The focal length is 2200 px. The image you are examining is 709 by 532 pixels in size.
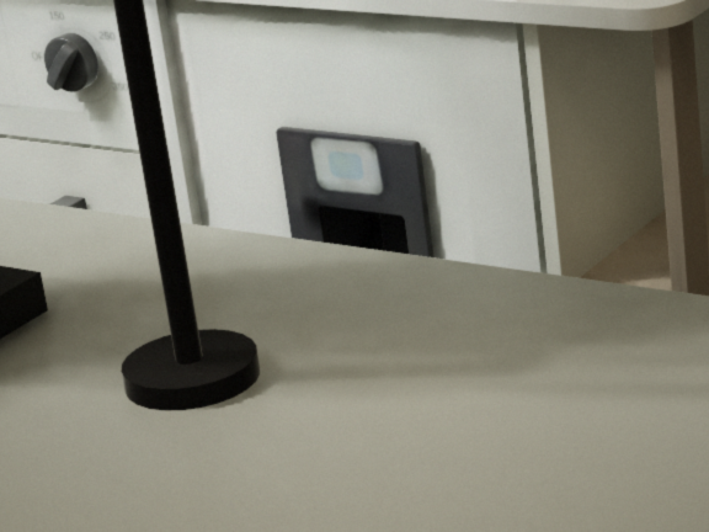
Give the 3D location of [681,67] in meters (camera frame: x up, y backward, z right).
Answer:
(0.114, -1.260, 0.188)

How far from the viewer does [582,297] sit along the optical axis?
1.157m

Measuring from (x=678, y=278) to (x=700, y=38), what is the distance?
0.739ft

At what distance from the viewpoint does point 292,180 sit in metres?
1.423

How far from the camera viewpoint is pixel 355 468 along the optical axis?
1011mm

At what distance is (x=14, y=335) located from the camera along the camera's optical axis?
1206mm

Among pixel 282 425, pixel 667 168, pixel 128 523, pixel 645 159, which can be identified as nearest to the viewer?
pixel 128 523

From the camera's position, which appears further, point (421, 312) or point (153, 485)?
point (421, 312)

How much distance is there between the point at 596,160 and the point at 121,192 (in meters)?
0.355

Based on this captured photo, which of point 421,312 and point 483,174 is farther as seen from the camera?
point 483,174

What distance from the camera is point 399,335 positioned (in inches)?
44.93

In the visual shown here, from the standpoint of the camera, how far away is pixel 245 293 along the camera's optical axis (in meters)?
1.219

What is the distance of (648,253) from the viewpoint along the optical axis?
1381 millimetres

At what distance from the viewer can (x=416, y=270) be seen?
121.9 cm

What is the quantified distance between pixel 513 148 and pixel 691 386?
1.020ft

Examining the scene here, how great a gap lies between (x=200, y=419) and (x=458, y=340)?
143 millimetres

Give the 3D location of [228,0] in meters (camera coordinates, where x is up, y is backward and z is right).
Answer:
(0.168, -1.391, -0.080)
